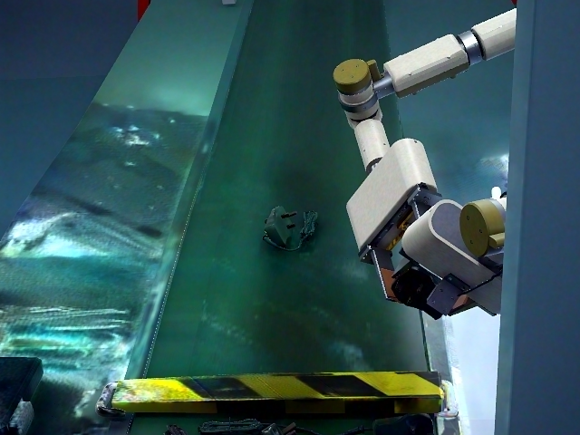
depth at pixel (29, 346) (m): 1.43
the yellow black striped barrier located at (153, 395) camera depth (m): 1.28
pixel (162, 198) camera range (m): 1.83
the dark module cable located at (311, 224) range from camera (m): 1.67
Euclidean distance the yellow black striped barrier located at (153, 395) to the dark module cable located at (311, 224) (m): 0.51
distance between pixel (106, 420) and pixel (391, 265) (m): 0.44
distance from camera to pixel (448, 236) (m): 1.00
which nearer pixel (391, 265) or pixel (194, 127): pixel (391, 265)
